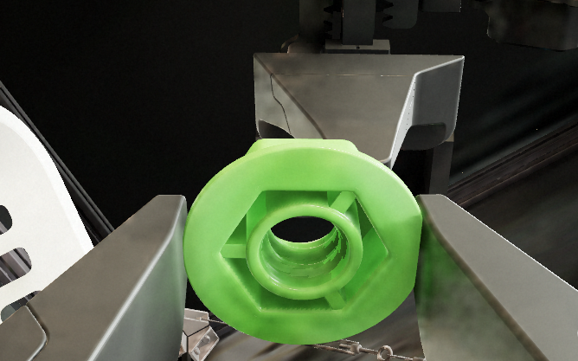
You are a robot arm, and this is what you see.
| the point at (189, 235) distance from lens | 104 millimeters |
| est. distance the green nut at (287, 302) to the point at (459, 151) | 659 millimeters |
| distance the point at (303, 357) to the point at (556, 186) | 283 millimeters |
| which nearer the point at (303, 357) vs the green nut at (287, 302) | the green nut at (287, 302) |
